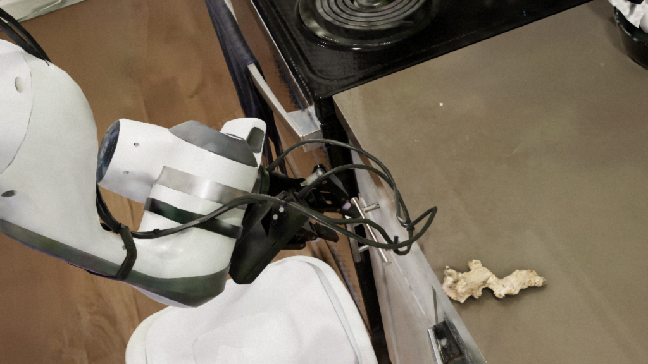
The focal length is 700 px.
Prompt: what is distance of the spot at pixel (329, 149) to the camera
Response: Estimated at 1087 mm.

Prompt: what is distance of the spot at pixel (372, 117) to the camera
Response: Estimated at 965 mm.

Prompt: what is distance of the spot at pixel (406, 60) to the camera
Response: Estimated at 1027 mm.

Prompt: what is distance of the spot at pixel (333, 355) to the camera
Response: Estimated at 1086 mm.

